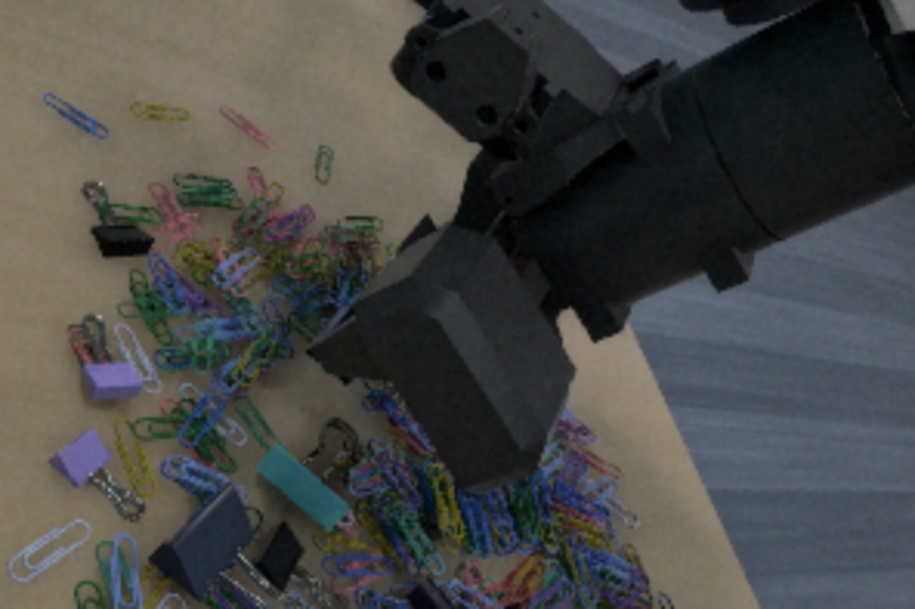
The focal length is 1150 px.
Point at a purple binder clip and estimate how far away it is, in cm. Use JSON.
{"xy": [75, 471], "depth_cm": 33.7}
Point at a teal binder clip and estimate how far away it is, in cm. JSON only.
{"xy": [307, 483], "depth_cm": 37.2}
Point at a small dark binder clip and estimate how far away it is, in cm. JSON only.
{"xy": [428, 601], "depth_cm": 37.6}
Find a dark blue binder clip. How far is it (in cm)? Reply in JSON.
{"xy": [214, 545], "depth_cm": 33.8}
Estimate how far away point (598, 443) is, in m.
0.507
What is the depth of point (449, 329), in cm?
28.0
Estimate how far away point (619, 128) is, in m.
0.317
